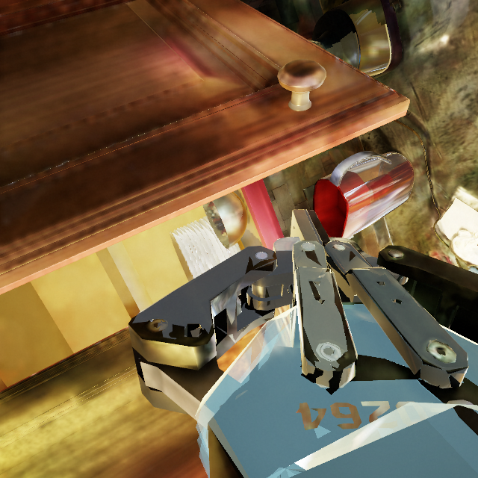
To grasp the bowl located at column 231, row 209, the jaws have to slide left.
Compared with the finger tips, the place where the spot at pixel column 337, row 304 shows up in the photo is lower.
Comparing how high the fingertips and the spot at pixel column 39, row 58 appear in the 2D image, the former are lower.
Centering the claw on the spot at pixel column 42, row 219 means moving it 13.8cm left and 0.0cm up.
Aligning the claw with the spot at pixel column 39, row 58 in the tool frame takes 21.4cm left and 8.0cm up.
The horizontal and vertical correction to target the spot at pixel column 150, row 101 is 9.7cm left and 5.0cm up.
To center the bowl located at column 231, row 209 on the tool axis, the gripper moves 3.8cm left and 14.3cm down.
